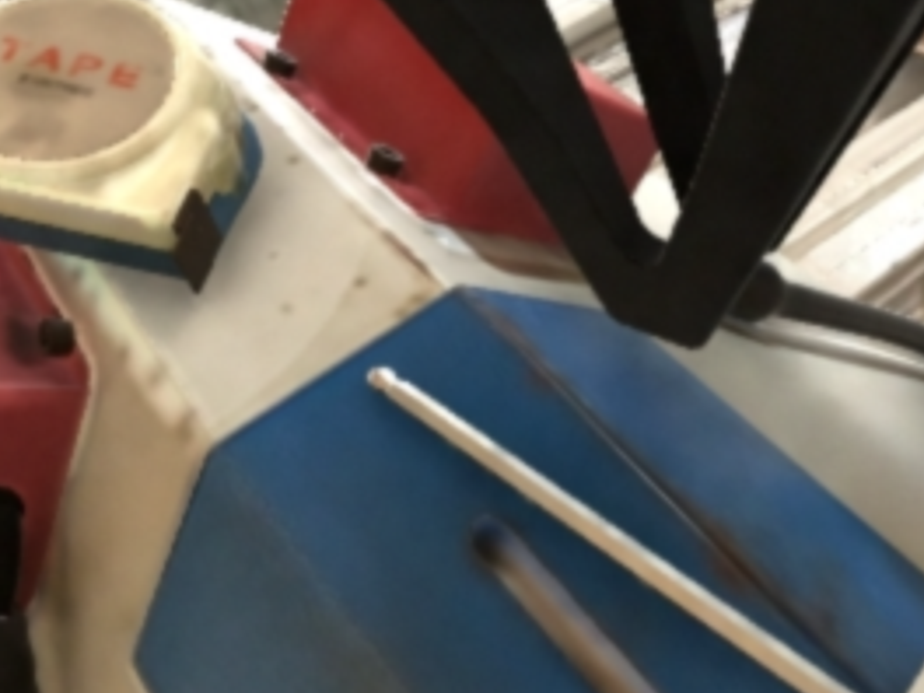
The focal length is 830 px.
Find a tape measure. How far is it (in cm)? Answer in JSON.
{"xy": [85, 71], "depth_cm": 18.3}
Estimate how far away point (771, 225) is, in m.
0.083
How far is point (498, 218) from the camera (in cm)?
24.1
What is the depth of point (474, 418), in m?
0.165
